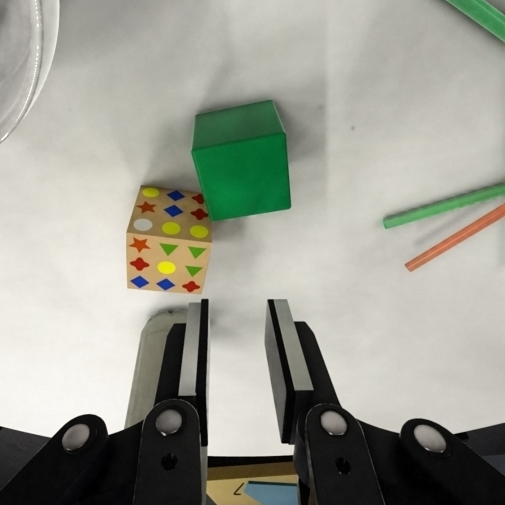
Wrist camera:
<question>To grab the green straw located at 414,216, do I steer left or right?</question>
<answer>right</answer>
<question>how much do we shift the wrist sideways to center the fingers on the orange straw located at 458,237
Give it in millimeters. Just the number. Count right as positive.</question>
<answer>+170</answer>
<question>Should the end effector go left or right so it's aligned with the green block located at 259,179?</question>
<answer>right</answer>
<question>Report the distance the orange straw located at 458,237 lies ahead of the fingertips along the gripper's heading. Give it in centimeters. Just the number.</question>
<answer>12.6</answer>
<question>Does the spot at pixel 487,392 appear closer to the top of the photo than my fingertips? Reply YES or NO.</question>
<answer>NO.</answer>
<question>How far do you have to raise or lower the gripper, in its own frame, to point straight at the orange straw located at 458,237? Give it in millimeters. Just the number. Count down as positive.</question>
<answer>+32</answer>
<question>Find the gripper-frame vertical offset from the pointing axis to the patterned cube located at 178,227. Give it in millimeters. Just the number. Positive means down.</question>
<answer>+11</answer>
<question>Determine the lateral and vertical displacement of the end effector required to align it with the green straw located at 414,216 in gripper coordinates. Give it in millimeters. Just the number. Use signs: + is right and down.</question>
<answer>+144, +22</answer>
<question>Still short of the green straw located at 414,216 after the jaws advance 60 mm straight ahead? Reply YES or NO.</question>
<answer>YES.</answer>
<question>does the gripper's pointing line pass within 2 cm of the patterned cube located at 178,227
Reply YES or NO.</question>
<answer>NO.</answer>
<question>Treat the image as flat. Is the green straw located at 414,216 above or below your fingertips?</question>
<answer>Above.</answer>
